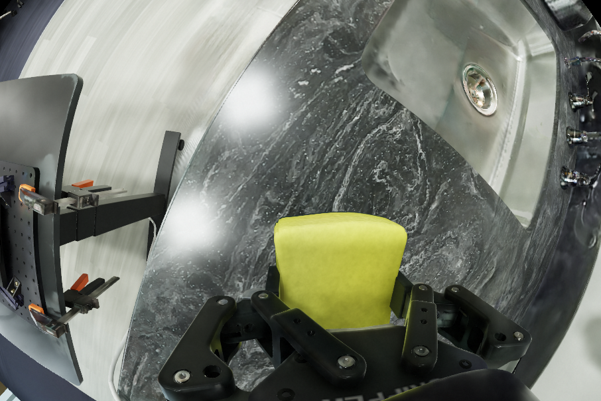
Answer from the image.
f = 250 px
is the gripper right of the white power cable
yep
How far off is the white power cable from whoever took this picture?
around 10.0 inches
